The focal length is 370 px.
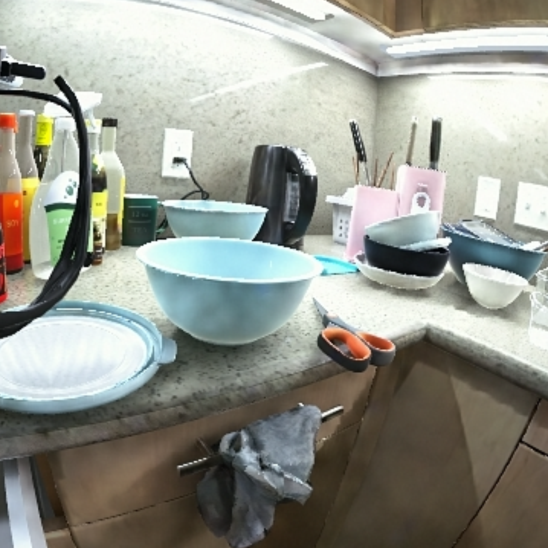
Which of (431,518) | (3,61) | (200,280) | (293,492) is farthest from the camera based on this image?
(431,518)

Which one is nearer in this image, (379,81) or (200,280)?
(200,280)

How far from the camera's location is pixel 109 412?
0.225 m

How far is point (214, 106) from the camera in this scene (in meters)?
0.835

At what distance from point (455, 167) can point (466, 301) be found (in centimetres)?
58.0

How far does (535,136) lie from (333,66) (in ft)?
2.113

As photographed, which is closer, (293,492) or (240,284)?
(240,284)

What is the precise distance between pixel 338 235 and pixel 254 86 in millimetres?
477

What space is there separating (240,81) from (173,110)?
0.207 meters

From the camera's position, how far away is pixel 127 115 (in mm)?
713

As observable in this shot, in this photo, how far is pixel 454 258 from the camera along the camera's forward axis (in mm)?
717

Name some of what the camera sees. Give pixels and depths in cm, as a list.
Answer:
- black bowl (373, 248): 62.5 cm
- grey dish towel (272, 449): 31.1 cm
- round plastic lid (81, 368): 25.7 cm
- light blue bowl (194, 290): 28.7 cm

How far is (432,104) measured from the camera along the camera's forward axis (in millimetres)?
1023

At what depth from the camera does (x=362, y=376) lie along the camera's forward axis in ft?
1.564

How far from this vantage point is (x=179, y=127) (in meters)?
0.797

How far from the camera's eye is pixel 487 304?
22.21 inches

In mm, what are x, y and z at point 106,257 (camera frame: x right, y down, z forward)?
(-306, -32, 619)

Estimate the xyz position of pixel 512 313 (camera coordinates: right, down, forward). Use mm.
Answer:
(432, 68, 565)
